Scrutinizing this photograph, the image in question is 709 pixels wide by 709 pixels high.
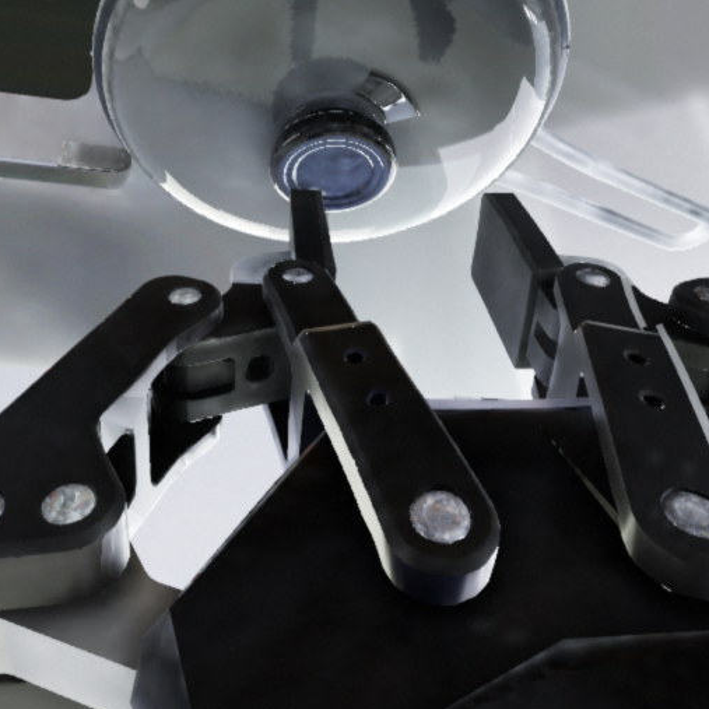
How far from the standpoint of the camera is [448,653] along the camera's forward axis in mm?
73

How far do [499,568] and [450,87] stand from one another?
0.130 metres

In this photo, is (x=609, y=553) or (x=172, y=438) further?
(x=172, y=438)

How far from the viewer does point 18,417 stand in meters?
0.090

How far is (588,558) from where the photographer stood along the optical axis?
3.26 inches

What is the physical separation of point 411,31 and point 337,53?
17 millimetres

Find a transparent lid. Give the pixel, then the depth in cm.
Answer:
(414,2), 15.7 cm

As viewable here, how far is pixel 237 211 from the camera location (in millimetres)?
216

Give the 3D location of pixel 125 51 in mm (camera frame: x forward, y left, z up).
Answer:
(167, 54, 71)

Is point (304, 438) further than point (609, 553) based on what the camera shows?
Yes

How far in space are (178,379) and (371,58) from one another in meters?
0.092

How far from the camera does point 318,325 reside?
0.364ft

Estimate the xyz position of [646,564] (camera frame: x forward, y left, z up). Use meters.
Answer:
(0.081, -0.028, -0.019)

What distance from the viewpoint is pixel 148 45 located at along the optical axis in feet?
0.537

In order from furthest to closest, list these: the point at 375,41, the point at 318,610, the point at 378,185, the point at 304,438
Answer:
the point at 378,185
the point at 375,41
the point at 304,438
the point at 318,610

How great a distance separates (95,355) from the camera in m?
0.102

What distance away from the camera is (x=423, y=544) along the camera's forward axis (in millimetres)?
75

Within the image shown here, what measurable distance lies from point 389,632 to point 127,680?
26 millimetres

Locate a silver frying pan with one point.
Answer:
[687,238]
